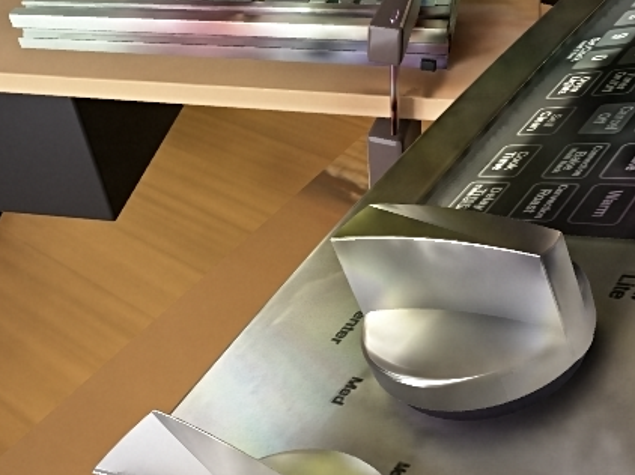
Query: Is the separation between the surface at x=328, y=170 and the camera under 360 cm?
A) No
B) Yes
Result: B
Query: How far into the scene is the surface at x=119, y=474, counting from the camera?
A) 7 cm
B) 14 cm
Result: B
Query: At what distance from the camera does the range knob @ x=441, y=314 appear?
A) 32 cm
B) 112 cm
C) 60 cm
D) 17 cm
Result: D
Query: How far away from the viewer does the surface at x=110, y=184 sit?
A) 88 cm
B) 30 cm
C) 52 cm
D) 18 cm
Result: A
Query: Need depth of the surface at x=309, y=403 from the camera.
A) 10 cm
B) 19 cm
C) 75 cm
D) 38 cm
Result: B
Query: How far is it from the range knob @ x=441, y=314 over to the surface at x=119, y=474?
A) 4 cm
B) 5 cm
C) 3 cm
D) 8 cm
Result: D
